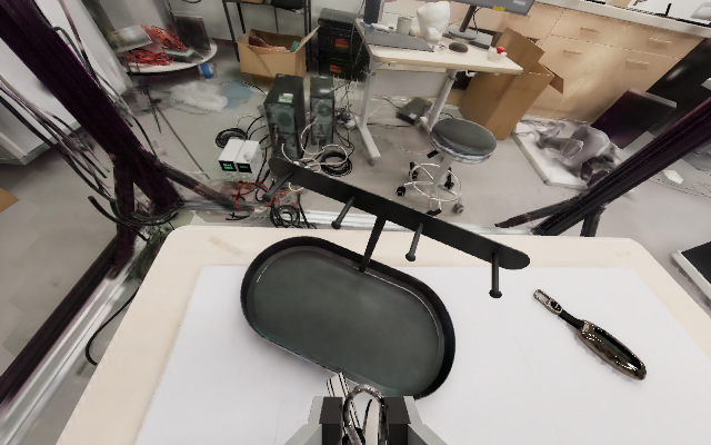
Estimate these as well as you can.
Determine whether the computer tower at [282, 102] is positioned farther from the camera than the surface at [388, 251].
Yes

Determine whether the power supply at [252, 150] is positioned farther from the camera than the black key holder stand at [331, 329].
Yes

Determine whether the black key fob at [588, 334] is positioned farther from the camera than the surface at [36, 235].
No

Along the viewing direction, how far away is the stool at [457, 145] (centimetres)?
Around 96.9 cm

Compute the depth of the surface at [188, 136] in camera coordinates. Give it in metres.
Around 1.453 m

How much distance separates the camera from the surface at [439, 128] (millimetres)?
Around 1038 mm

